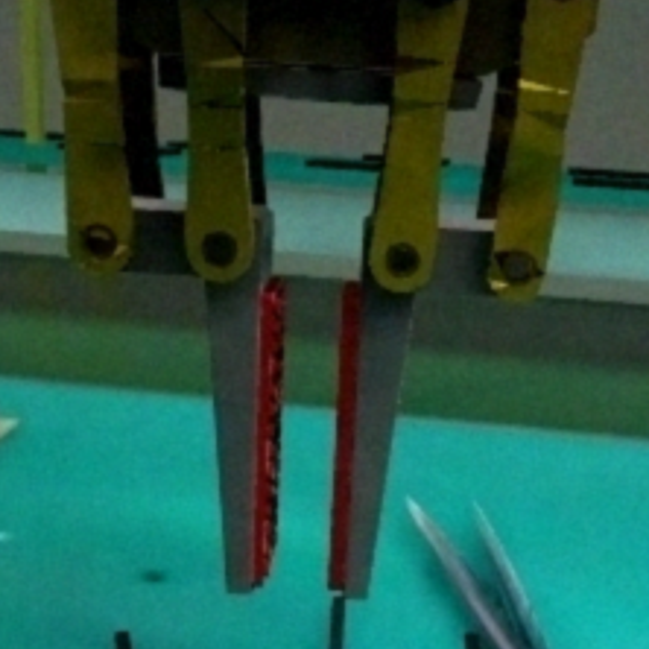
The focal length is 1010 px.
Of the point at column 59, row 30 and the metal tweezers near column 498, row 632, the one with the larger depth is the metal tweezers near column 498, row 632.
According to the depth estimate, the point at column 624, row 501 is 33.7 centimetres from the camera.
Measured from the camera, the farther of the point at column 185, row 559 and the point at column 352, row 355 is the point at column 185, row 559.
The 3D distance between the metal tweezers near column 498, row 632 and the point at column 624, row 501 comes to 12.8 centimetres.
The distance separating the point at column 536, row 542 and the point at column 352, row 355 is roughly 14.7 centimetres.
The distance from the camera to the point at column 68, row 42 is 16.6 centimetres.
